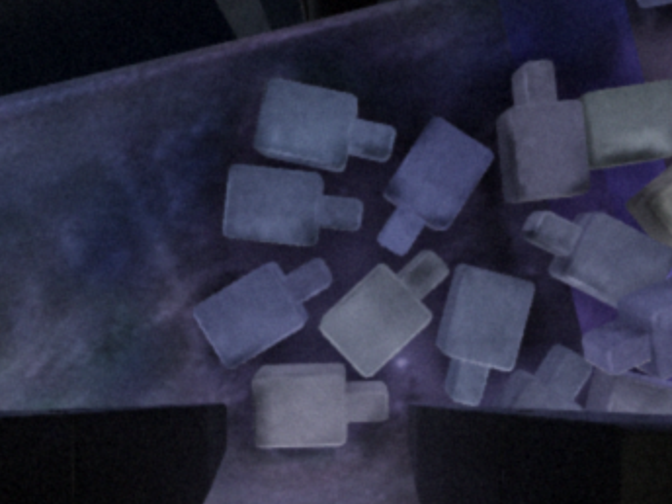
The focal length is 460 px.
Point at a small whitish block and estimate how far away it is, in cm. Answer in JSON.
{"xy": [352, 319], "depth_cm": 10.6}
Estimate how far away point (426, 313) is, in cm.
10.6
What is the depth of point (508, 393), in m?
0.111
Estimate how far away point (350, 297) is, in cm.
10.6
